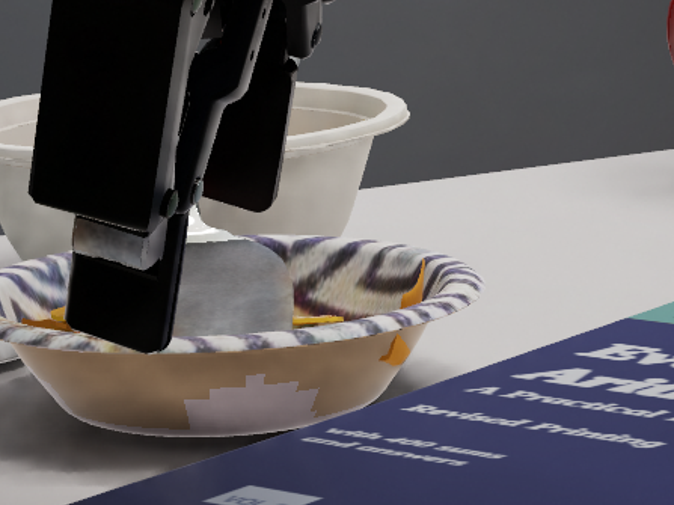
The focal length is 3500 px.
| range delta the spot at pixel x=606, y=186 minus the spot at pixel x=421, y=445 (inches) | 21.1 |
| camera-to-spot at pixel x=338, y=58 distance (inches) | 97.6 |
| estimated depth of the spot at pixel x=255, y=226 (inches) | 43.5 |
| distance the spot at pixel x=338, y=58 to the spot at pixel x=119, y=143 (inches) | 70.8 |
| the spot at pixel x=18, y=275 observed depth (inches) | 40.2 |
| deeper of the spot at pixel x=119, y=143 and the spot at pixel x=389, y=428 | spot at pixel x=389, y=428 |
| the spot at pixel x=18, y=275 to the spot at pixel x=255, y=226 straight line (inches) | 4.3 |
